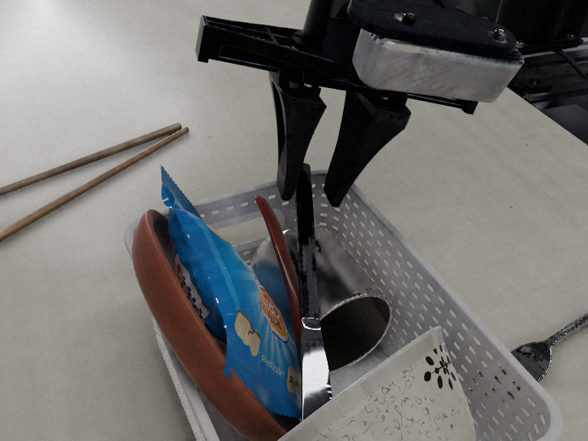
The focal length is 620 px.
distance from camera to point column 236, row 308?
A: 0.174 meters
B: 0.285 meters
B
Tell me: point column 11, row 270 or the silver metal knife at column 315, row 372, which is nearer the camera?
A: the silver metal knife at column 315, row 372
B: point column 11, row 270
A
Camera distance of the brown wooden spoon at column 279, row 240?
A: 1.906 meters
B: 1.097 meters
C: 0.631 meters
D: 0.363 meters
D
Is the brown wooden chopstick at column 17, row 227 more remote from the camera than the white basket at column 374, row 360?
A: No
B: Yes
B
